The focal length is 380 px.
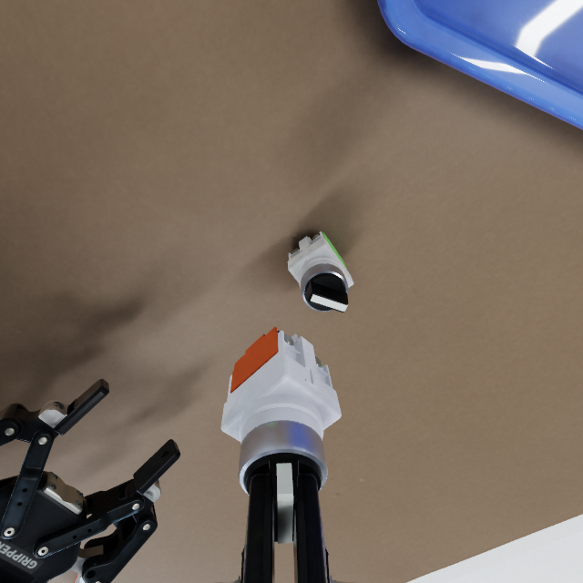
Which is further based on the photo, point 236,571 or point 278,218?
point 236,571

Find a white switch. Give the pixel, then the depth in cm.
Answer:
(275, 417), 11.7 cm

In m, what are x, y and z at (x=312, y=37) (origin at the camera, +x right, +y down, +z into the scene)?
(0.012, -0.142, 0.216)

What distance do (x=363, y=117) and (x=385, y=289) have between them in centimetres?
11.9

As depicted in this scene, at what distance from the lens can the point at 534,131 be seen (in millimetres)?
242

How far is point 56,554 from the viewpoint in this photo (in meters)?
0.237

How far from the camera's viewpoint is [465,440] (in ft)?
1.180

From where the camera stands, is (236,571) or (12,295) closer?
(12,295)

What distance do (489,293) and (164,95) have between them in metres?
0.264

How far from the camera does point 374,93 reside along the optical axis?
9.03 inches

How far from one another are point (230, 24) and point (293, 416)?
212 millimetres

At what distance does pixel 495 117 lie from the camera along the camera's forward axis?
238 mm

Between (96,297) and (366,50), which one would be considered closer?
(366,50)

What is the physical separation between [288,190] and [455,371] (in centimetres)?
20.8

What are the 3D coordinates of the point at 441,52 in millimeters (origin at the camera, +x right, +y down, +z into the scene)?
(76, -122, 198)

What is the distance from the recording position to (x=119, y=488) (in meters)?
0.271

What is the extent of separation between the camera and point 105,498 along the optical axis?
0.261 metres

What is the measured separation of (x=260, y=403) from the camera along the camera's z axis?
12.3cm
